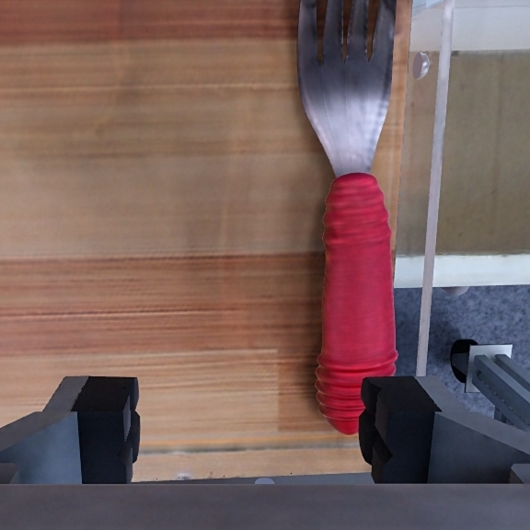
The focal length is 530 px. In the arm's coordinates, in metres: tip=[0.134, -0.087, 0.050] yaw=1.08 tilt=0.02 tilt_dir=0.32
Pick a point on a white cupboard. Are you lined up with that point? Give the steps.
White cupboard: at (482, 273)
Where the gripper would land: (237, 322)
Error right in the picture ~ 0.114 m
Error up in the picture ~ -0.007 m (as if seen from straight overhead; perspective puts the point's pixel above the landing spot)
Picture right, in the arm's axes = (cos(yaw), sin(yaw)) = (cos(1.08), sin(1.08)) = (0.471, 0.882)
Picture up, in the arm's axes = (-sin(yaw), cos(yaw)) = (-0.882, 0.471)
Move = error right * picture right + error up * picture up = 0.114 * (0.471, 0.882) + (-0.007) * (-0.882, 0.471) = (0.060, 0.097) m
Target = tip + move = (0.134, -0.087) + (0.060, 0.097) = (0.194, 0.010) m
Distance to move = sqrt(0.060**2 + 0.097**2) = 0.114 m
Lined up (within 0.02 m)? 0.114 >= 0.02, so no
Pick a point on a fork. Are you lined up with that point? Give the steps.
Fork: at (355, 354)
Where the gripper would land: (237, 322)
Error right in the picture ~ 0.031 m
Error up in the picture ~ -0.004 m
Picture right, in the arm's axes = (cos(yaw), sin(yaw)) = (cos(1.08), sin(1.08)) = (0.471, 0.882)
Picture up, in the arm's axes = (-sin(yaw), cos(yaw)) = (-0.882, 0.471)
Move = error right * picture right + error up * picture up = 0.031 * (0.471, 0.882) + (-0.004) * (-0.882, 0.471) = (0.018, 0.025) m
Target = tip + move = (0.134, -0.087) + (0.018, 0.025) = (0.152, -0.062) m
Distance to move = sqrt(0.018**2 + 0.025**2) = 0.031 m
Lined up (within 0.02 m)? 0.031 >= 0.02, so no
